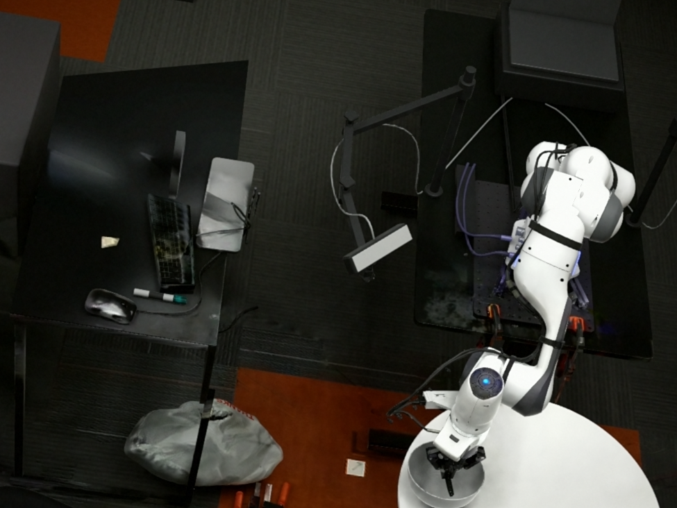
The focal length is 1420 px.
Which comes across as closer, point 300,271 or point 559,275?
point 559,275

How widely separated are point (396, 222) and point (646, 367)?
92.6 cm

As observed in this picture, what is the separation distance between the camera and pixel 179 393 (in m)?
4.069

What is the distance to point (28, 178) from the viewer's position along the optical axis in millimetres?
4225

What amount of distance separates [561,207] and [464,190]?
81.0cm

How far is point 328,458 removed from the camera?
400.9 cm

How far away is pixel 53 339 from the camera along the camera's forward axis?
4.118 m

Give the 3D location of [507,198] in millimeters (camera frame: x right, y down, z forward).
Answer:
(444, -147, 3725)

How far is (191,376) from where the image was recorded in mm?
4115

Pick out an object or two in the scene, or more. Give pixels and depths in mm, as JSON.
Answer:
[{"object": "box", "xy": [608, 98], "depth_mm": 3979}, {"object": "computer mouse", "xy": [103, 301], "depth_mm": 3244}, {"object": "screw clamps", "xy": [271, 507], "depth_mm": 3801}, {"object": "dark keyboard", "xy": [167, 249], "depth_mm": 3386}]

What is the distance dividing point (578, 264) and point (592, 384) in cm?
83.7

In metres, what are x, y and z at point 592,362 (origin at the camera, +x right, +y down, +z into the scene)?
(0.790, 0.338, 4.398)

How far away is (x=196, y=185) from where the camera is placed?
3586mm

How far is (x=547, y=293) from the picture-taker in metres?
2.868

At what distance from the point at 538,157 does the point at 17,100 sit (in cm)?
183.3

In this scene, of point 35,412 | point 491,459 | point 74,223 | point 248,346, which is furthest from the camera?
point 248,346

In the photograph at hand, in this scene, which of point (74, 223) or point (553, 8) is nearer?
point (74, 223)

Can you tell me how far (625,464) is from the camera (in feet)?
10.714
